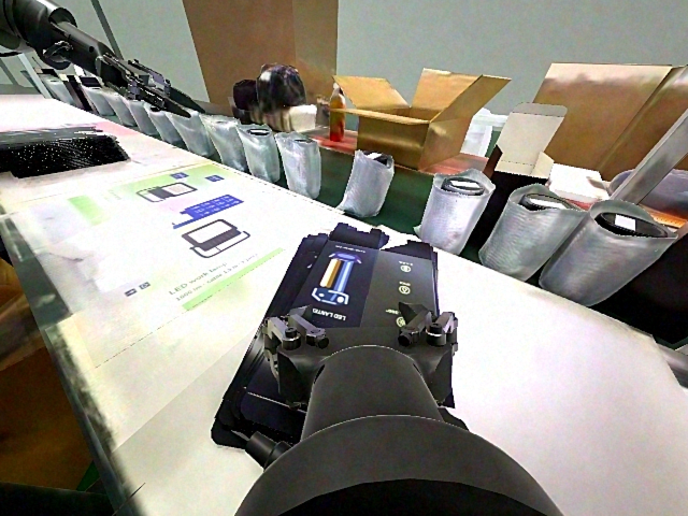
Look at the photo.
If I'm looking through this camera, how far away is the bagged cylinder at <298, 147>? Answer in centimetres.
Depth: 45.9 cm.
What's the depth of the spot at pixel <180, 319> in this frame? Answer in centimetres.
I'd estimate 25.0 cm.
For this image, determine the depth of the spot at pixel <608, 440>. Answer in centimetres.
Maybe 18.5 cm.
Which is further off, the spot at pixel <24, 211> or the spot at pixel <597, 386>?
The farther one is the spot at pixel <24, 211>.
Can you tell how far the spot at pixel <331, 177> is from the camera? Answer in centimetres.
The spot at pixel <331, 177> sits about 68.1 cm away.
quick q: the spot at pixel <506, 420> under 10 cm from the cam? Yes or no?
no
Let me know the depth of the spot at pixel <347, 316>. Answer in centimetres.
22.5 cm from the camera.
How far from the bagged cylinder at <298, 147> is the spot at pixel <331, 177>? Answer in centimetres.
It's about 23.0 cm.
